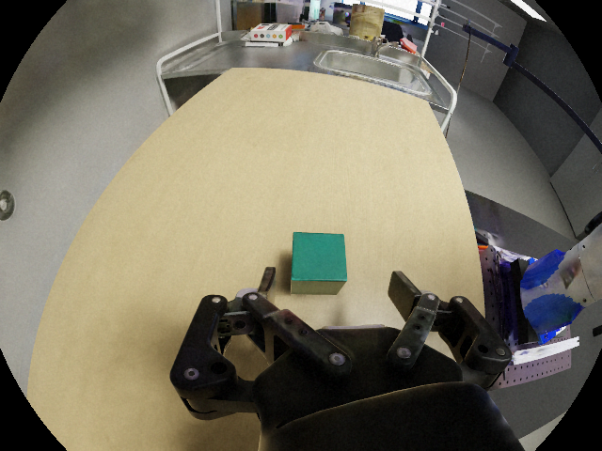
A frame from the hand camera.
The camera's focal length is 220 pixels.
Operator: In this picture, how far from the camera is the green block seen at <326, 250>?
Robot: 20.6 cm
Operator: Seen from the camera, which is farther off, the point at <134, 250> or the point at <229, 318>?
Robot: the point at <134, 250>
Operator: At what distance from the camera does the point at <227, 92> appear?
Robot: 48.2 cm
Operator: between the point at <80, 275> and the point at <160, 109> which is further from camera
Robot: the point at <160, 109>
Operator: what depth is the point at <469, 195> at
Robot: 45.7 cm
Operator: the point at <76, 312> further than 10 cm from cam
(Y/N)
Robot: Y
